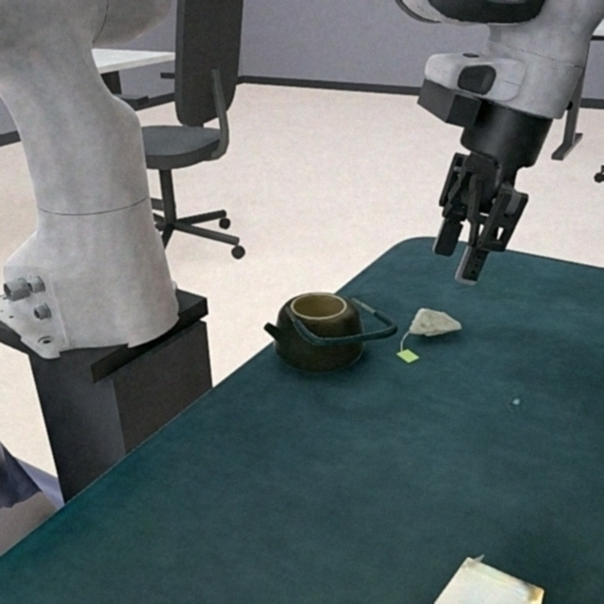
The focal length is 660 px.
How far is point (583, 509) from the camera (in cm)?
48.5
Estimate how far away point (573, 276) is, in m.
0.841
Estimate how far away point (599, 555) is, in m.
0.447
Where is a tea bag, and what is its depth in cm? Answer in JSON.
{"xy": [426, 317], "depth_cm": 70.4}
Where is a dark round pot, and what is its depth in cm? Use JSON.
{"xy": [324, 334], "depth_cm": 63.2}
